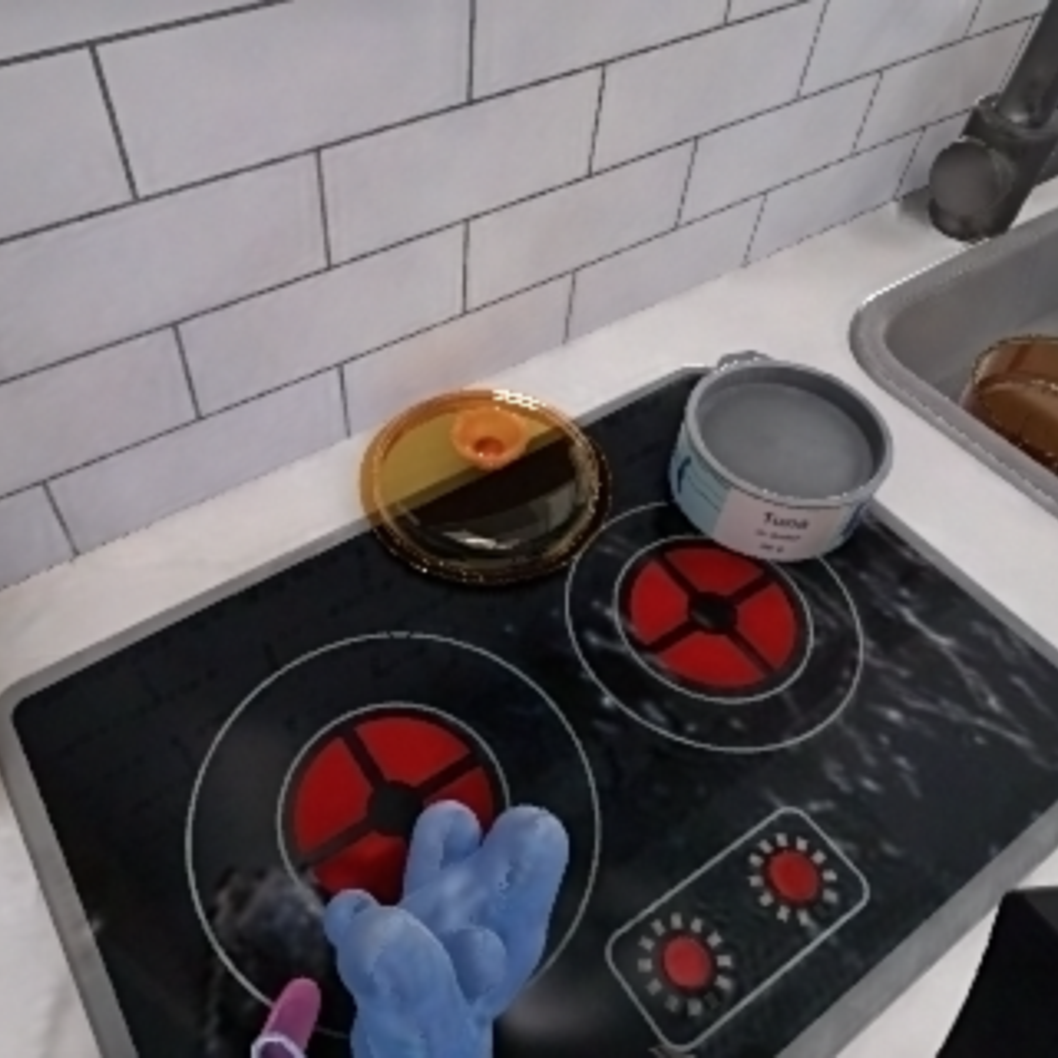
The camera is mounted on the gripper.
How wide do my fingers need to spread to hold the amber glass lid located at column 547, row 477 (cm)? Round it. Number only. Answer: 8
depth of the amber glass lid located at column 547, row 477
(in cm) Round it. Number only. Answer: 29
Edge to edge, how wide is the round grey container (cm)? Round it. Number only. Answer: 6
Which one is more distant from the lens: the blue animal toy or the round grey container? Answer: round grey container
